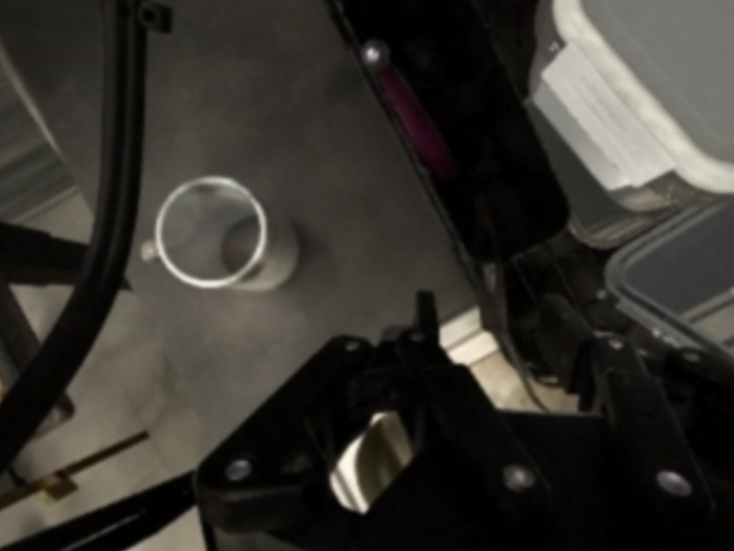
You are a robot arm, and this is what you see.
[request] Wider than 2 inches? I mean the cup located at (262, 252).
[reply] Yes
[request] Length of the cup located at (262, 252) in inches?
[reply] 4.1
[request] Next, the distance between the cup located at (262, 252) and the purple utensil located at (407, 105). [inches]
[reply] 5.6
